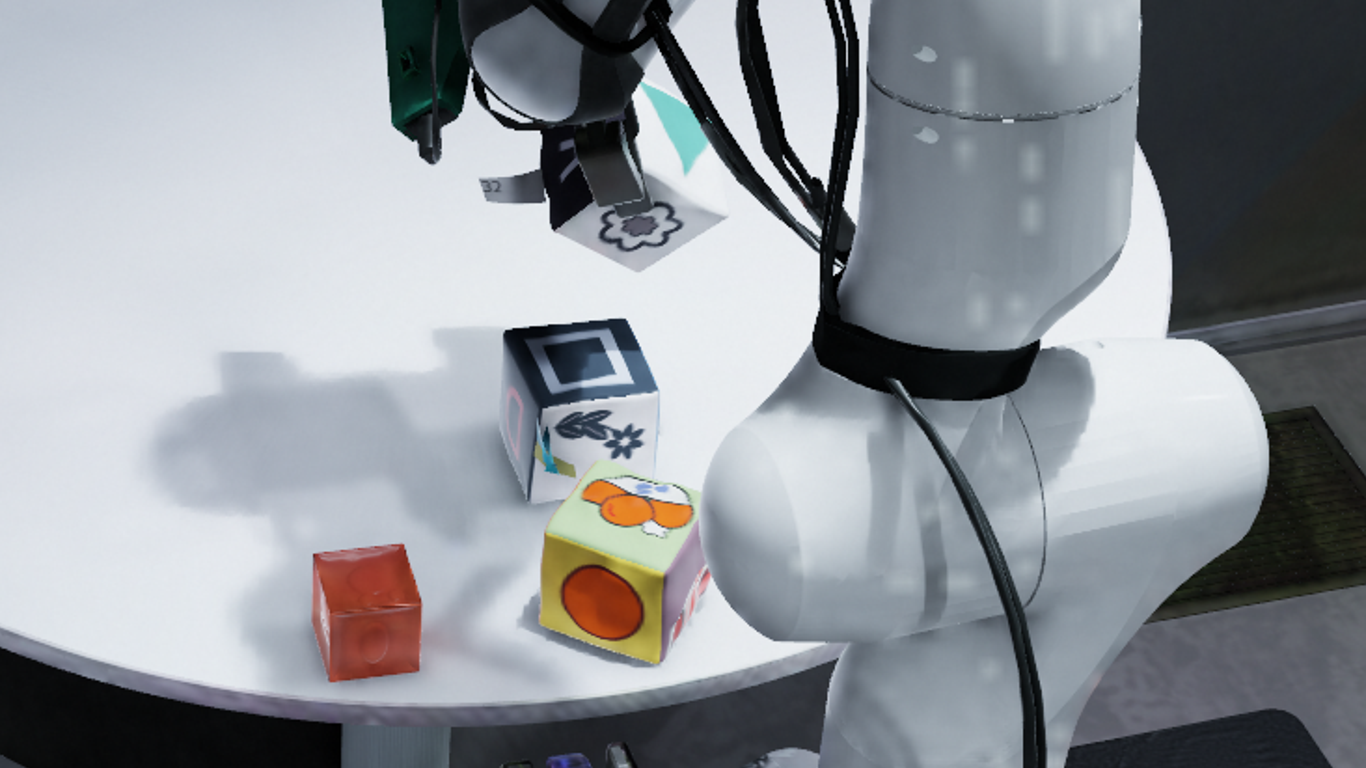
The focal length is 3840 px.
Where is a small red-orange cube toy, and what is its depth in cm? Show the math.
Location: (366, 629)
Edge pixels: (359, 548), (374, 676)
Span in the image = sqrt((374 - 359)^2 + (676 - 548)^2) = 129 px
Actual span ≈ 7.3 cm
Depth = focal length * actual span / span in the image = 3840 * 7.3 / 129 = 217.3 cm
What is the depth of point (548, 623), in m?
2.211
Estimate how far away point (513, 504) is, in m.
2.303
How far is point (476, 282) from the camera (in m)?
2.466
